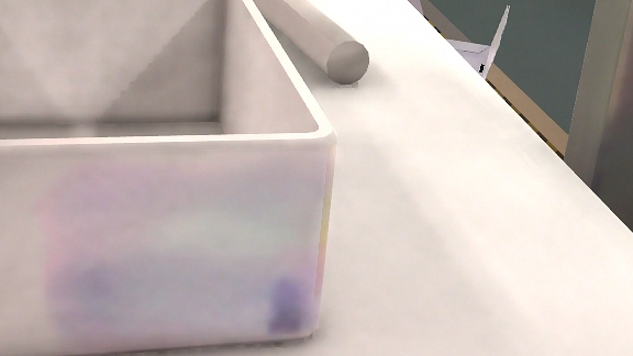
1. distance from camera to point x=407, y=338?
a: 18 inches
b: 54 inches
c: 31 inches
a
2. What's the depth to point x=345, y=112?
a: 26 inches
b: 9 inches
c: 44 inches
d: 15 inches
a
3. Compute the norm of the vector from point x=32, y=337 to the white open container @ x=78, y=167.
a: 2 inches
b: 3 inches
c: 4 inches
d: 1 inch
b
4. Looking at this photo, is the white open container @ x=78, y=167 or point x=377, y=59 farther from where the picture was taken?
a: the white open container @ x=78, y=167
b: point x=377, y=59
b
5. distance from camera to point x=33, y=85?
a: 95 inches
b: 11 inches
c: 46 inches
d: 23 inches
d
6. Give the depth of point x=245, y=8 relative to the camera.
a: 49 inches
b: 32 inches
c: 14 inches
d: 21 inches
d
